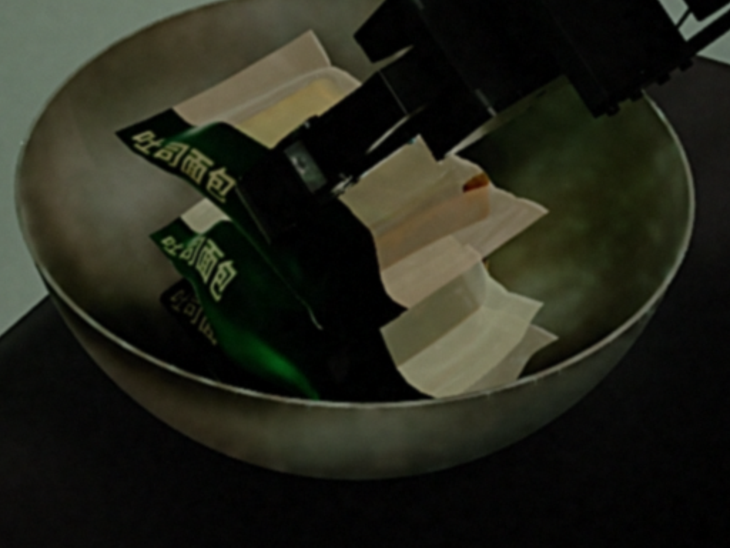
**Which one's nearer, the point at 171,307 or the point at 702,219? Format: JSON**
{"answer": "point at 171,307"}

**Depth of the point at 482,47 from the viewer in mm? Format: JSON**
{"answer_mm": 484}

**Check whether the distance from the camera to the point at 241,525 is below 2000 mm. Format: JSON**
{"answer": true}

**Depth estimate for the point at 518,530, please. Use mm. Format: JSON**
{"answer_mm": 651}

**I need the actual distance from the point at 43,350 to the point at 171,307, not the on-screen one. Use mm. Format: JSON**
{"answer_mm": 78}

**Compute the depth of the point at 106,404 in camera coordinates. Use mm. Format: JSON**
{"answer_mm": 701}

**Estimate the camera's range to the point at 43,350. Use mm. Format: JSON**
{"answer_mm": 724}

